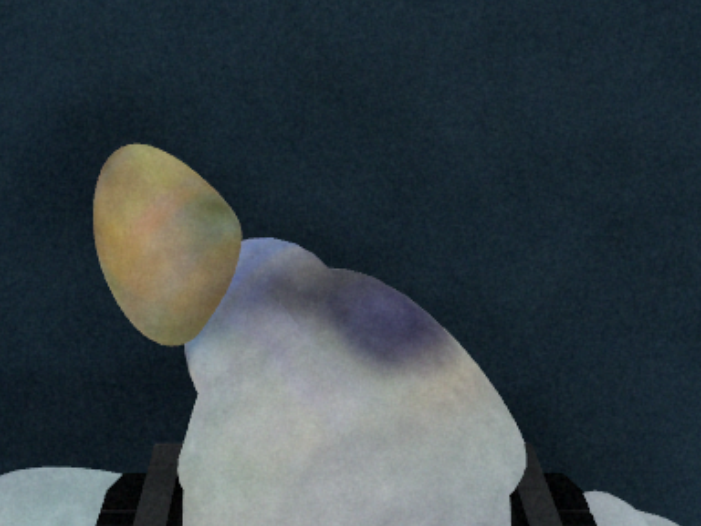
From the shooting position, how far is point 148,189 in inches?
6.20

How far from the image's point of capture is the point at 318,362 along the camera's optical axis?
0.161m

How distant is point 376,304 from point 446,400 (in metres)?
0.020

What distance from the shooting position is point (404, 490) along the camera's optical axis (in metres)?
0.155

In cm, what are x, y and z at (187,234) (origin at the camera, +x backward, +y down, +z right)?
(-15.6, -0.4, -2.5)

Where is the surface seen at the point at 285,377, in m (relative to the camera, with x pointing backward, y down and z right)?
(-0.160, 0.018, -0.010)

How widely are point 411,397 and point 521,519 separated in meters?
0.025

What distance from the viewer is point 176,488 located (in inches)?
6.45

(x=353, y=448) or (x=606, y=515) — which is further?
(x=606, y=515)

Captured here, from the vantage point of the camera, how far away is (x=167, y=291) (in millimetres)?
158

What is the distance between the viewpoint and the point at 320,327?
0.165 m

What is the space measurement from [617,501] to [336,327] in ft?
0.190

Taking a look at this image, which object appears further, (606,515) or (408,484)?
(606,515)

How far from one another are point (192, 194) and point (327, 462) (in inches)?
1.81

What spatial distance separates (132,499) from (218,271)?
0.134 ft

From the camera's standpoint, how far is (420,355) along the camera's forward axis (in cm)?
16.8

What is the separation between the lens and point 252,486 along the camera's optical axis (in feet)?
0.509

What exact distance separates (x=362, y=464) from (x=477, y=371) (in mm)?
33

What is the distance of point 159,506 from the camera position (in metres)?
0.159

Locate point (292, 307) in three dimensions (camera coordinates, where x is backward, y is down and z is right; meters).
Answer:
(-0.166, 0.007, -0.009)
